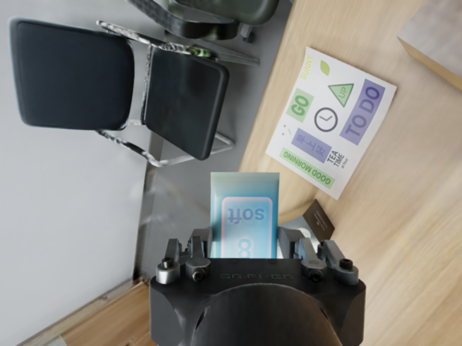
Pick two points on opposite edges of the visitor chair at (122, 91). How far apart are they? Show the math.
Physical size ≈ 44.8 cm
Endpoints: (113, 141), (135, 31)
Size in pixels = √((135 - 113)² + (141 - 31)²) = 112 px
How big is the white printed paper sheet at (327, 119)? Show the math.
Physical size ≈ 18.6 cm
Endpoints: (302, 177), (352, 66)
Size in pixels = √((352 - 302)² + (177 - 66)²) = 122 px
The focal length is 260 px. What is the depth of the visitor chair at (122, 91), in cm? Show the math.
Distance = focal length × physical size / size in pixels = 260 × 44.8 / 112 = 104.0 cm
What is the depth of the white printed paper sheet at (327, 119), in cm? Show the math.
Distance = focal length × physical size / size in pixels = 260 × 18.6 / 122 = 39.6 cm
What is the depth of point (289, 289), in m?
0.086
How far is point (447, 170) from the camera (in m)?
0.341
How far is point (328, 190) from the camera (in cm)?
43.7
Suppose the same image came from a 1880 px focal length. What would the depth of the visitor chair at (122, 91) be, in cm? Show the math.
Distance = focal length × physical size / size in pixels = 1880 × 44.8 / 112 = 752.0 cm
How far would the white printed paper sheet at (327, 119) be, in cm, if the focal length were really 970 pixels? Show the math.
Distance = focal length × physical size / size in pixels = 970 × 18.6 / 122 = 147.9 cm
